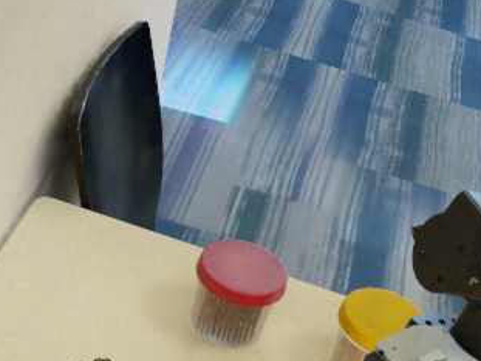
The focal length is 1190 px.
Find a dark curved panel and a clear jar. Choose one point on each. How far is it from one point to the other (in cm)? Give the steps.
Dark curved panel: pixel (126, 101), depth ≈ 151.3 cm
Clear jar: pixel (242, 333), depth ≈ 119.1 cm
Gap across the image ≈ 32.3 cm
Depth gap = 151.3 − 119.1 = 32.2 cm
Total distance = √(gap across the image² + depth gap²) = √(32.3² + 32.2²) = 45.6 cm
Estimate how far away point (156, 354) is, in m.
1.16
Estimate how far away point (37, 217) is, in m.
1.28
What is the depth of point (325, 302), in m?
1.32
